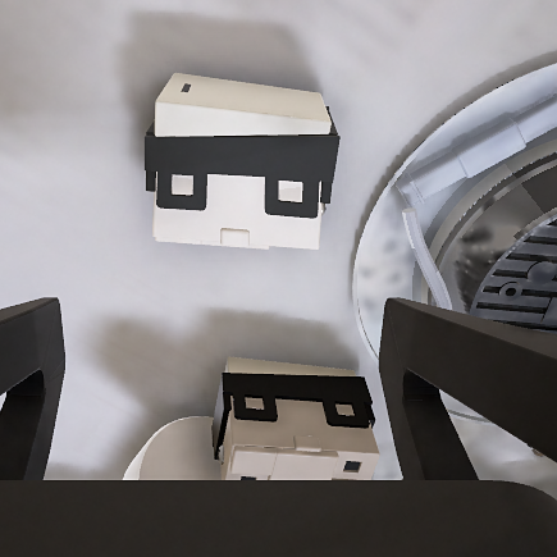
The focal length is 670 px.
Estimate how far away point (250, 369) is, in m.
0.200
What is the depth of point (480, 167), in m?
0.164
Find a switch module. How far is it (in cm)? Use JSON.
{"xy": [222, 177], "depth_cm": 14.9}
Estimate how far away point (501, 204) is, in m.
0.161
